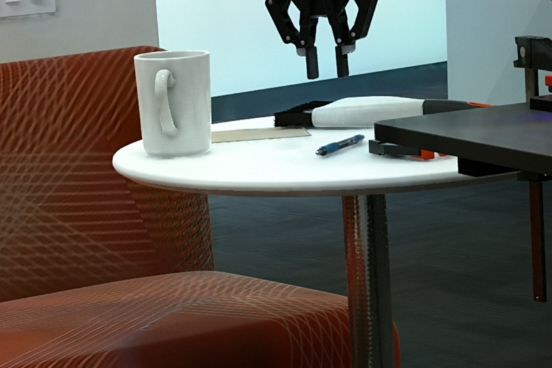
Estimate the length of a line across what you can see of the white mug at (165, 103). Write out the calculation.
Physical span: about 8.7 cm
Edges: (138, 104), (210, 102)
Span in pixels = sqrt((210 - 138)^2 + (104 - 102)^2) = 72 px
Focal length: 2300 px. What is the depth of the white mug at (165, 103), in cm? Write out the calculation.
Distance = focal length * physical span / span in pixels = 2300 * 8.7 / 72 = 277.9 cm
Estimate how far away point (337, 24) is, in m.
2.692
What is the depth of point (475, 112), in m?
2.358
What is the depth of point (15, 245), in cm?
346.0
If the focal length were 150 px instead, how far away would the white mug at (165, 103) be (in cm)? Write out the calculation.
Distance = focal length * physical span / span in pixels = 150 * 8.7 / 72 = 18.1 cm
